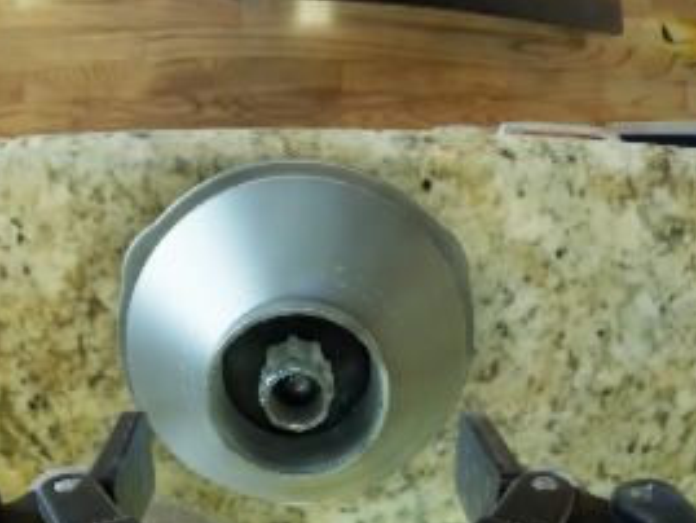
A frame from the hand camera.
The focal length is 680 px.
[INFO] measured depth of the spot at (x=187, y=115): 113.9 centimeters
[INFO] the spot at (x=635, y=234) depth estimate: 28.6 centimeters
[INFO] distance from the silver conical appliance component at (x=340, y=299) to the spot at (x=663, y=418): 19.7 centimeters
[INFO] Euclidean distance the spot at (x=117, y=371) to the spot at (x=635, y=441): 24.7 centimeters
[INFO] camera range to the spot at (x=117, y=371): 27.9 centimeters
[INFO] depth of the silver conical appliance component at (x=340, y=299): 20.7 centimeters
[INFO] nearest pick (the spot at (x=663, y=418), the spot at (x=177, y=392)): The spot at (x=177, y=392)
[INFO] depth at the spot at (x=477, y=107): 117.4 centimeters
